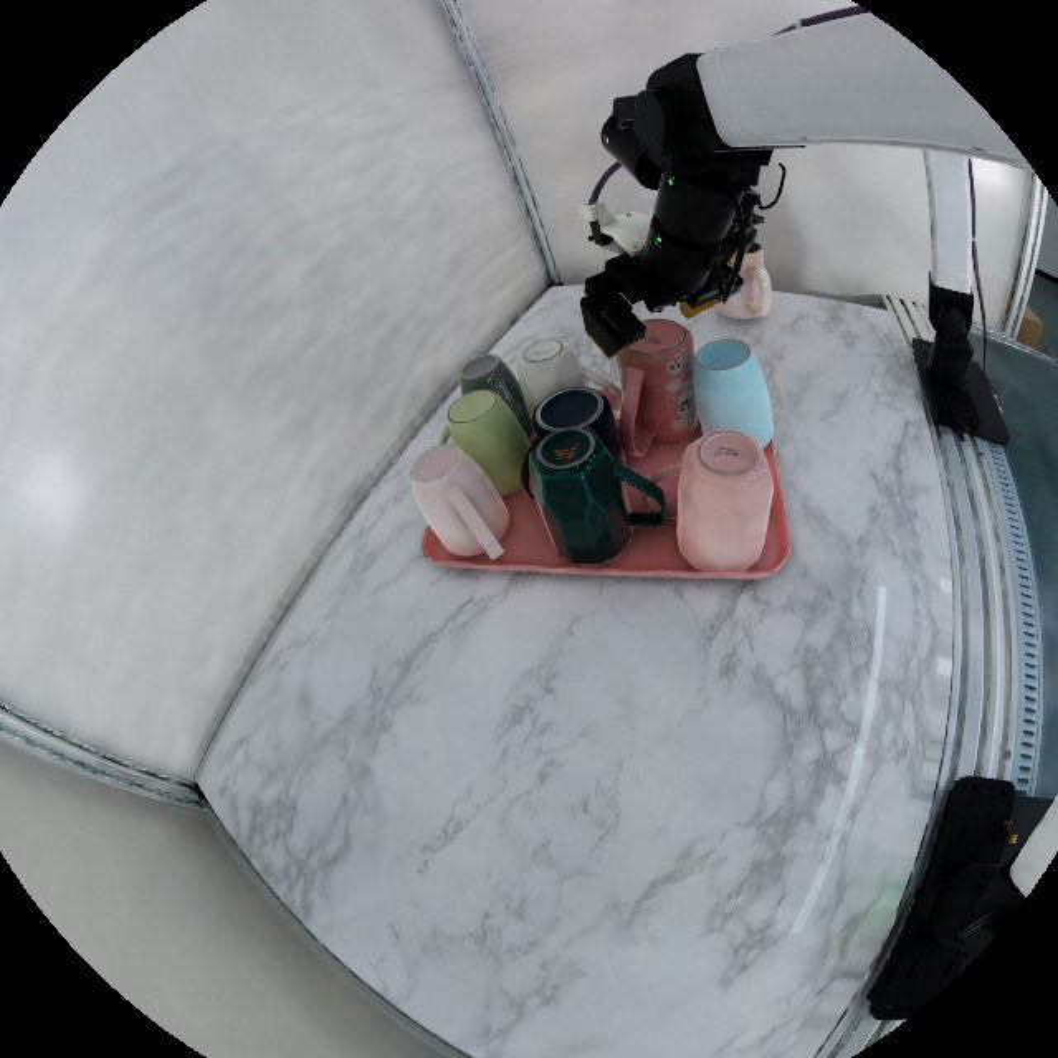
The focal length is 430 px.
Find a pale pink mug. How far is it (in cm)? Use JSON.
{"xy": [443, 478], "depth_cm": 38.0}
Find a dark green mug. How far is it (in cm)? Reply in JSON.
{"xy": [605, 521], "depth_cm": 35.5}
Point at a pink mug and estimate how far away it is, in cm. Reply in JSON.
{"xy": [714, 475], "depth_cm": 28.1}
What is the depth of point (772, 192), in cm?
51.4
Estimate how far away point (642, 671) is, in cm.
32.8
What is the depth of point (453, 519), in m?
0.405
